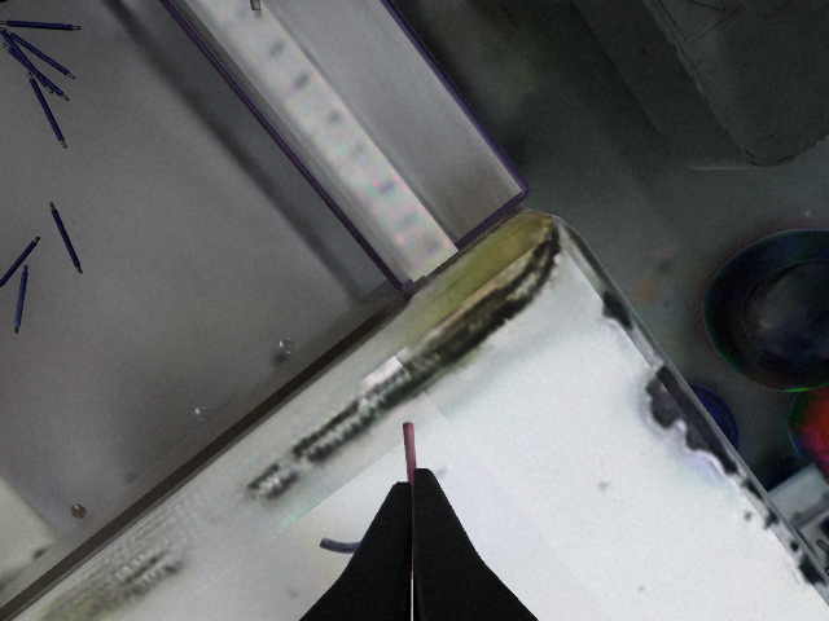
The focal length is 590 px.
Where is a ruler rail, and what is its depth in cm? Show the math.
Pixel: (364, 136)
Opposite edges: (281, 149), (418, 37)
Size in pixels = √((418 − 281)² + (149 − 37)²) = 177 px
Actual size ≈ 4.1 cm
Distance = focal length × actual size / size in pixels = 590 × 4.1 / 177 = 13.7 cm
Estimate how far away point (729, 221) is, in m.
0.975
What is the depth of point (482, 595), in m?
0.064
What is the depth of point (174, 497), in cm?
14.5
